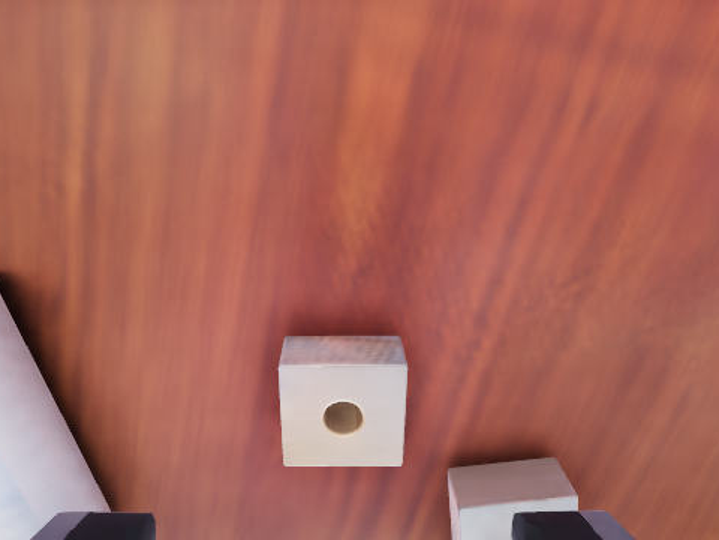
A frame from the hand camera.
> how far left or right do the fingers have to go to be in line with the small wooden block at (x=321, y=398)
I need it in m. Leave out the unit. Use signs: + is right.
-0.003
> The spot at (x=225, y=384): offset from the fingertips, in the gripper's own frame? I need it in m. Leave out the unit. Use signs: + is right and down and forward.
(-0.029, -0.015, 0.046)
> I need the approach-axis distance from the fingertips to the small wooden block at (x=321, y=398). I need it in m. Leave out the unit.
0.030
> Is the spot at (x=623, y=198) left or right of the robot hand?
right
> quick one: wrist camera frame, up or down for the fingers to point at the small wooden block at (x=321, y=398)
up
